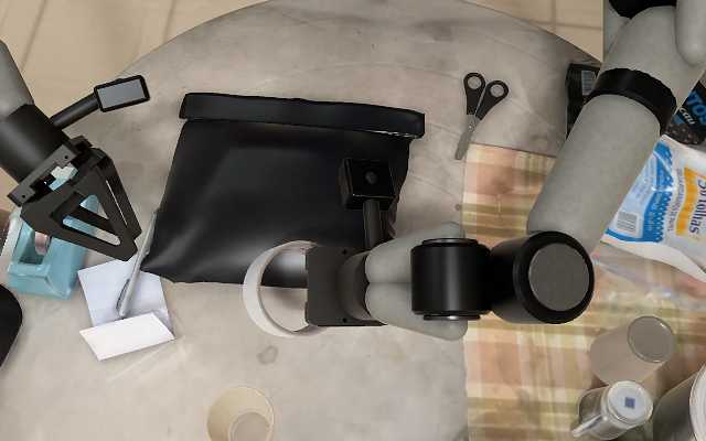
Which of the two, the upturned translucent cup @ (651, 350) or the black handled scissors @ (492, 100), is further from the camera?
black handled scissors

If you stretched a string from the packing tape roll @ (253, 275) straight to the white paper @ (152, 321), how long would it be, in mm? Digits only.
221

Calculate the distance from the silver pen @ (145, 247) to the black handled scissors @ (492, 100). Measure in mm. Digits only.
497

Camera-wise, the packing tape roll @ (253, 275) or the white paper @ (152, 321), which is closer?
packing tape roll

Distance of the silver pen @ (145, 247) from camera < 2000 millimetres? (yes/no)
yes

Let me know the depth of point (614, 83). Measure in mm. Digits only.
534

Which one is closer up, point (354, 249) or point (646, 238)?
point (354, 249)

